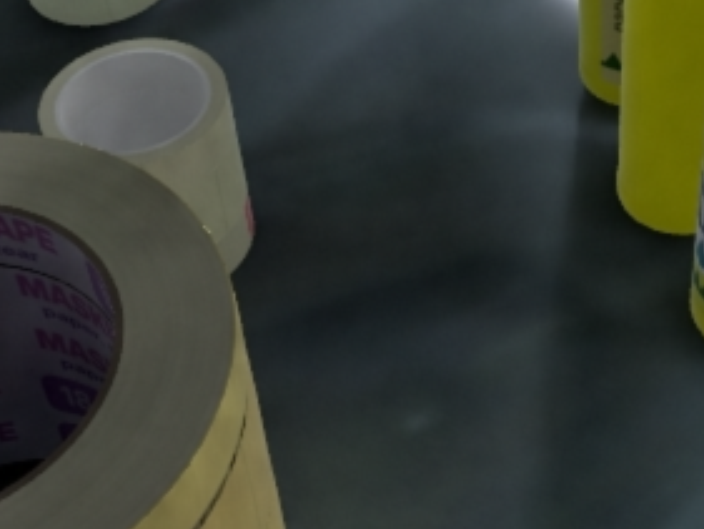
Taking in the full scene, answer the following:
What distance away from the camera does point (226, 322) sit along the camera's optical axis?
0.308 meters

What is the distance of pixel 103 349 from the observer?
348 mm

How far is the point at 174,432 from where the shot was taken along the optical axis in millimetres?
291

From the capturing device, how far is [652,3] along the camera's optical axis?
37.5 cm

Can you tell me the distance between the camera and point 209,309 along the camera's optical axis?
1.017 ft

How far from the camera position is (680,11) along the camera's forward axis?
37.2 cm

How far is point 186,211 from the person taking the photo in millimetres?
328

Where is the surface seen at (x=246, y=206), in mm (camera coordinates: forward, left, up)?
(430, 27, 15)

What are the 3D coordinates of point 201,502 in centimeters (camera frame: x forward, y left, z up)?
(29.5, 2.6, -4.2)

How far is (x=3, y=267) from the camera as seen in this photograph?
13.57 inches

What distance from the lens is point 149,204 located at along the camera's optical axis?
33.0 centimetres
